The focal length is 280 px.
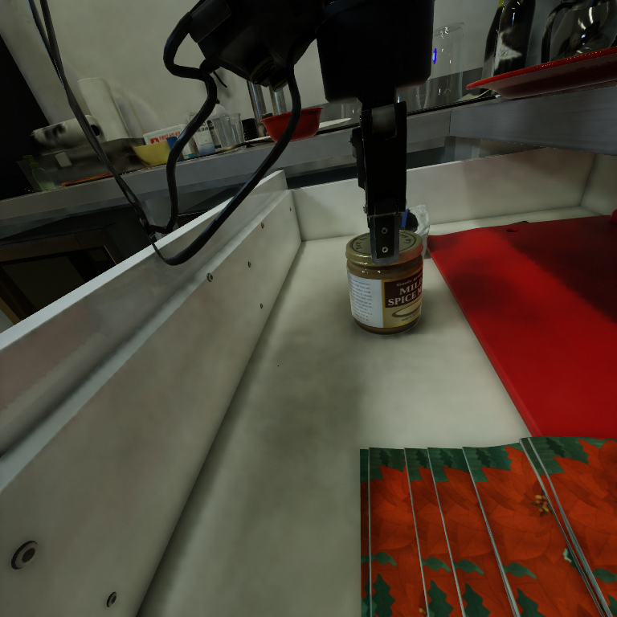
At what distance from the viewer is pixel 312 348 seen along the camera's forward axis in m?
0.29

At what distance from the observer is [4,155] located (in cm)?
110.1

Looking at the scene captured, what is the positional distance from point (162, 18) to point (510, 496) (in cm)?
165.8

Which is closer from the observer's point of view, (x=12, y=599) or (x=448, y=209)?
(x=12, y=599)

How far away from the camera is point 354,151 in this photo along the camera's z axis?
0.21m

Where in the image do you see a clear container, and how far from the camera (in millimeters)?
(225, 131), 1022 millimeters

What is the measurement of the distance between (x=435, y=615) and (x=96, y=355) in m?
0.20

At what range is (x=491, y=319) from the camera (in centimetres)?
26.8

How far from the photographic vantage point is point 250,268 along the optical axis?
0.32 metres

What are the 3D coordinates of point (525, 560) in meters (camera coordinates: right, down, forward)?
(0.100, 0.117, 0.130)

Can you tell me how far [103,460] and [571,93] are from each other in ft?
1.27

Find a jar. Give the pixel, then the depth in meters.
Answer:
(390, 314), 0.270 meters

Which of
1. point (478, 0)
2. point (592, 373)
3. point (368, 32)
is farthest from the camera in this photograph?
point (478, 0)

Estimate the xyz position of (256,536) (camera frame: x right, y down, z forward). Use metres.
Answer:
(-0.030, 0.132, 0.162)

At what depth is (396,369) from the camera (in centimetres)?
24.9

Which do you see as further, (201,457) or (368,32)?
(201,457)

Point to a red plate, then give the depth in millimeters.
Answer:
(541, 75), 280 millimeters

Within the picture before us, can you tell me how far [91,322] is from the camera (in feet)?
0.48

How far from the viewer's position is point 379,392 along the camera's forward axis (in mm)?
232

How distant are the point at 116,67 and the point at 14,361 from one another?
5.343ft
